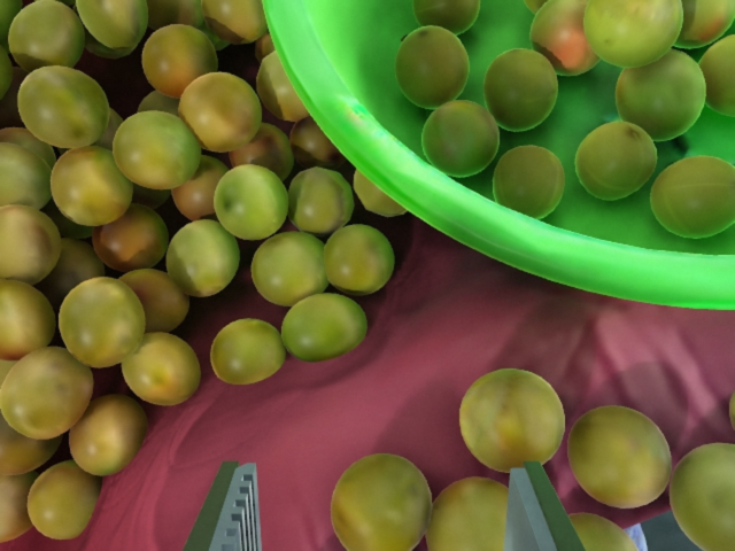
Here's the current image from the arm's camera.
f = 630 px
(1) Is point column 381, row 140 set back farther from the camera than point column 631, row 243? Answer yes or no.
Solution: no
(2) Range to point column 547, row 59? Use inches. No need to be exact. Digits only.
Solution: 10
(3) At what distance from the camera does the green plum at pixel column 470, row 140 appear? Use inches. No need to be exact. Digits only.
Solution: 10
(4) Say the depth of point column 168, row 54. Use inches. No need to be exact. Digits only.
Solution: 11
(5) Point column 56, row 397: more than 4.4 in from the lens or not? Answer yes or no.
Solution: yes
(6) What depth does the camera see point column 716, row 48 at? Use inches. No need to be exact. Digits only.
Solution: 10
